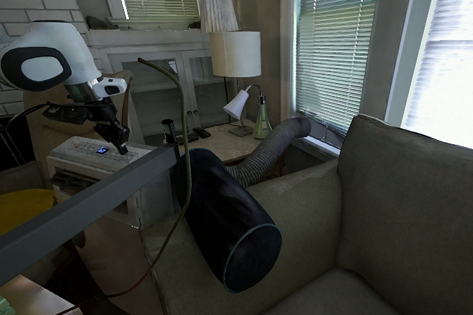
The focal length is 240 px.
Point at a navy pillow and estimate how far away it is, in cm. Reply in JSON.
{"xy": [232, 253], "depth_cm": 45.3}
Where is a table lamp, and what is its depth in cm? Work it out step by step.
Pixel: (228, 48)
Endpoints: (212, 63), (261, 61)
Apparent size = sqrt((261 - 212)**2 + (63 - 61)**2) = 49 px
Physical size ~ 28.7 cm
Depth = focal length * physical size / apparent size = 240 * 28.7 / 49 = 140.6 cm
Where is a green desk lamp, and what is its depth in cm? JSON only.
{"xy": [234, 108], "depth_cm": 129.4}
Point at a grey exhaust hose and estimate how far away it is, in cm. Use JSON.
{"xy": [254, 172], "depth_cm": 112.0}
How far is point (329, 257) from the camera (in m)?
0.77
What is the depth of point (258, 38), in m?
1.31
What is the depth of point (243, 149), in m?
1.39
